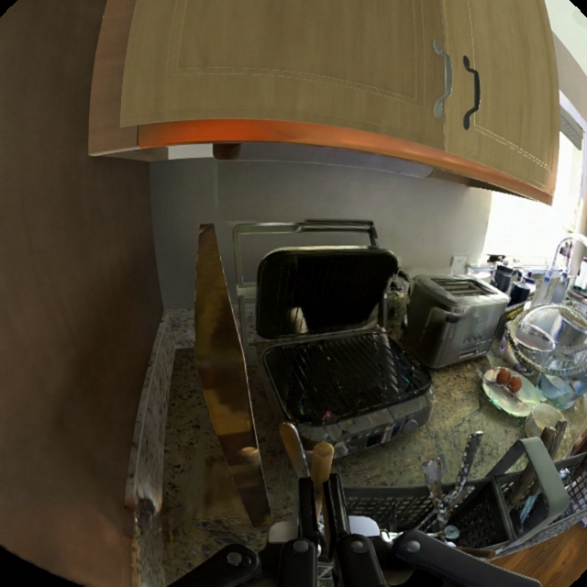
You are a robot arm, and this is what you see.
How much more must the gripper move forward for its fingers to be level with the silver utensil at (436, 477), in cm? 9.9
Check whether the black open contact grill at (340, 371) sits less than 17cm away from the jaw tips. Yes or no? no
What lateral offset do the fingertips have to make up to be aligned with the long brown slab at (220, 392), in cm? left by 5.8
How far is the silver utensil at (436, 477) laterally from where the fingertips are, in cm? right by 14.0
how far up or down should you move the gripper, in its own frame, to line up on the long brown slab at (220, 392), in cm? up by 2.2
How much higher or lower than the tool line is the silver utensil at (436, 477), as seen by the wrist camera, in cm? down by 11.7
